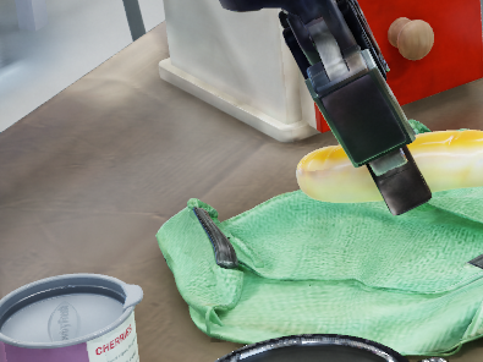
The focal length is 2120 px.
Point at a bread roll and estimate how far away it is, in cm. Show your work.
Location: (456, 159)
Opposite edges: (454, 131), (461, 188)
Apparent size = sqrt((461 - 454)^2 + (188 - 131)^2) = 57 px
Actual size ≈ 2.9 cm
Depth = focal length * actual size / apparent size = 2120 * 2.9 / 57 = 107.9 cm
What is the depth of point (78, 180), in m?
1.189
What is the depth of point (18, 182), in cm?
119.4
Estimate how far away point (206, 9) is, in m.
1.248
